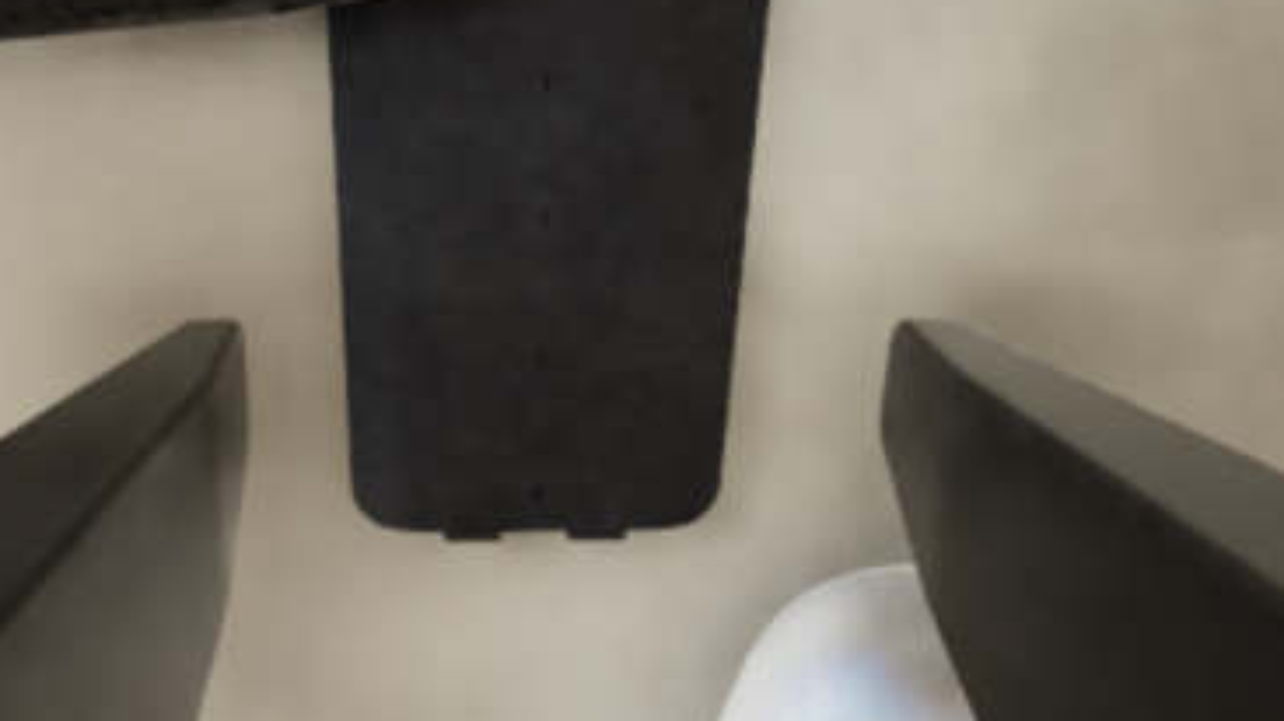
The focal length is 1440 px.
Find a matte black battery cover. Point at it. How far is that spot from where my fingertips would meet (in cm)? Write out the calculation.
Where the fingertips would meet: at (564, 384), depth ≈ 11.1 cm
Matte black battery cover: at (586, 232), depth ≈ 12.1 cm
Forward = object depth − fingertip depth = 12.1 − 11.1 = 1.0 cm
Right of the fingertips ≈ 0.3 cm
Down from the fingertips ≈ -1.2 cm
Distance = √(forward² + right² + down²) = √(1.0² + 0.3² + (-1.2)²) = 1.6 cm
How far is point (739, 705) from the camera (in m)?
0.14
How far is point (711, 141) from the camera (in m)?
0.12
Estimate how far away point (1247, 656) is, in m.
0.07
